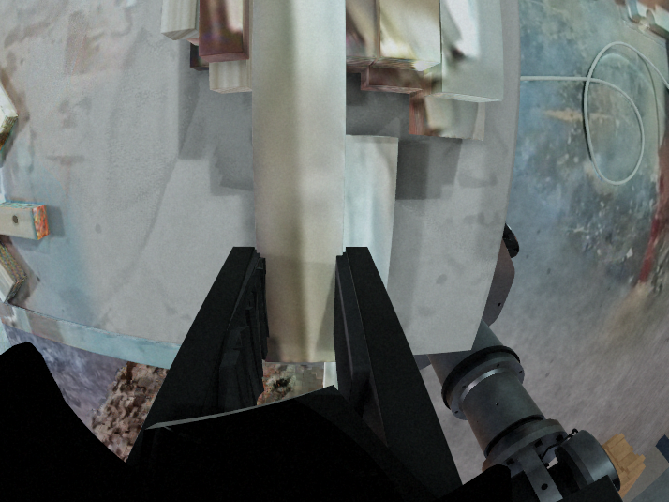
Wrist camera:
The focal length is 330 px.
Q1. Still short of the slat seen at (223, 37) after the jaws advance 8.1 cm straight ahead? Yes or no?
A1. No

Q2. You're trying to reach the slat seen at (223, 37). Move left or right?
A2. left

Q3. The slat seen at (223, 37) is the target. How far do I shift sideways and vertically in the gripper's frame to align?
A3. Left: 3.4 cm and up: 8.4 cm

